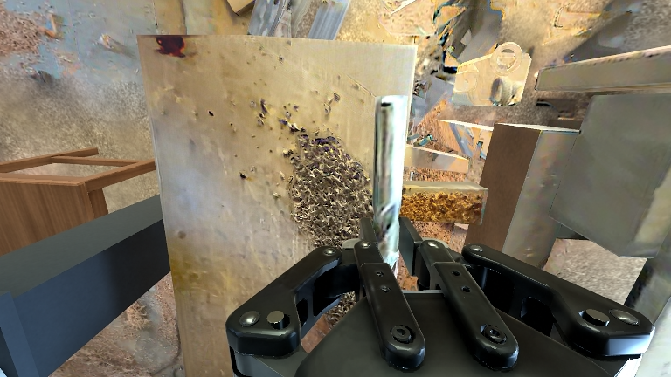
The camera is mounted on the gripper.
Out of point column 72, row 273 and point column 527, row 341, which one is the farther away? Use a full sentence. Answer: Of point column 72, row 273 and point column 527, row 341, the more remote from the camera is point column 72, row 273.
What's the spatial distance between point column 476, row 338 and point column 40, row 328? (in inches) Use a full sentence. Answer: In the real scene, point column 476, row 338 and point column 40, row 328 are separated by 17.7 in, point to point.
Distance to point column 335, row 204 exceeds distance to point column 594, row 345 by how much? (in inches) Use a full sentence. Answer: Measured from the camera, point column 335, row 204 sits behind point column 594, row 345 by 8.3 in.
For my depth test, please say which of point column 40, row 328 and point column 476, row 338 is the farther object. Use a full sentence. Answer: Of point column 40, row 328 and point column 476, row 338, the one with the larger depth is point column 40, row 328.
